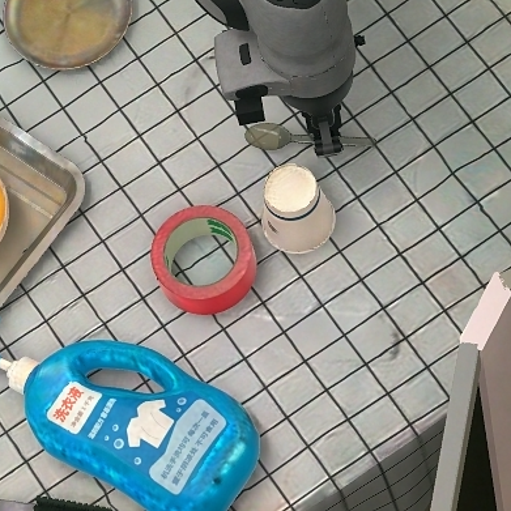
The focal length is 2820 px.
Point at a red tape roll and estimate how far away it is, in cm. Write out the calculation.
Location: (209, 216)
Edge pixels: (186, 208), (221, 312)
Size in pixels = sqrt((221 - 186)^2 + (312 - 208)^2) = 110 px
True size: about 10.8 cm
Depth = focal length * true size / size in pixels = 2820 * 10.8 / 110 = 276.9 cm
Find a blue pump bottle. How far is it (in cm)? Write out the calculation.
Location: (188, 430)
Edge pixels: (79, 470), (148, 348)
Size in pixels = sqrt((148 - 79)^2 + (470 - 348)^2) = 140 px
True size: about 13.5 cm
Depth = focal length * true size / size in pixels = 2820 * 13.5 / 140 = 271.9 cm
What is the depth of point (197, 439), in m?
2.652
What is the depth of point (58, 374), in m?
2.704
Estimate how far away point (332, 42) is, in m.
2.554
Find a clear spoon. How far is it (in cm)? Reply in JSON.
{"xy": [271, 133], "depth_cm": 283.1}
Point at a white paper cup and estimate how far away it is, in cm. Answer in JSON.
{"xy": [301, 200], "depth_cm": 271.4}
